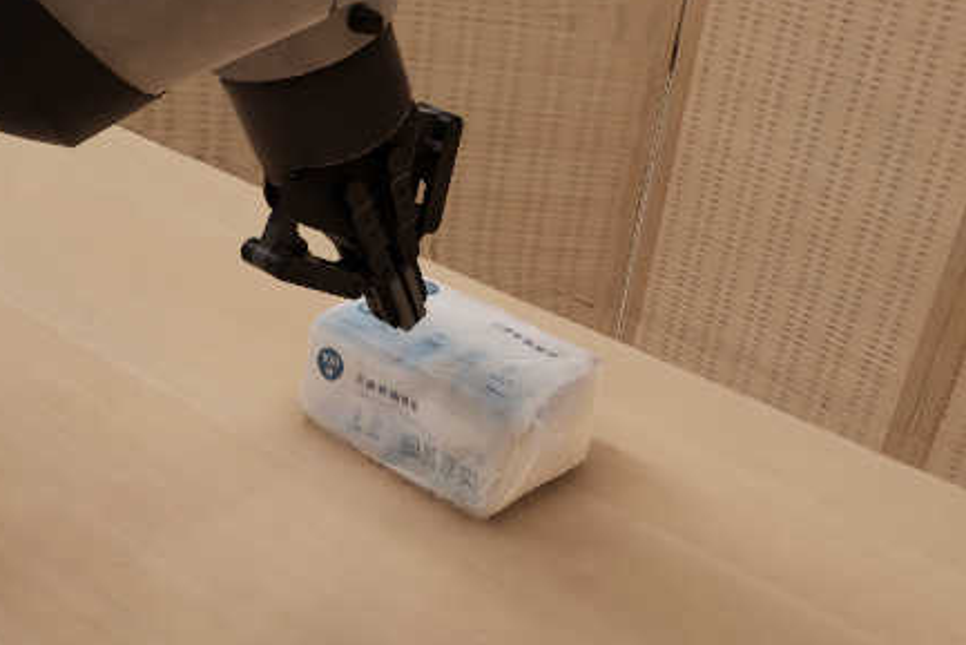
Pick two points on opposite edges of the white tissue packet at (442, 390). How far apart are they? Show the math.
Physical size ≈ 16.9 cm
Edge pixels: (310, 327), (584, 458)
Size in pixels = sqrt((584 - 310)^2 + (458 - 327)^2) = 304 px
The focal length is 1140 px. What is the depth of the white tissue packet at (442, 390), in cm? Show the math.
Depth = focal length * physical size / size in pixels = 1140 * 16.9 / 304 = 63.4 cm
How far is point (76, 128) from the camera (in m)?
0.311
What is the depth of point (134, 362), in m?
0.692
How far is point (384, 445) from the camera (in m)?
0.627
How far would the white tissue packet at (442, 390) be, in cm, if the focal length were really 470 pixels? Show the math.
Depth = focal length * physical size / size in pixels = 470 * 16.9 / 304 = 26.1 cm
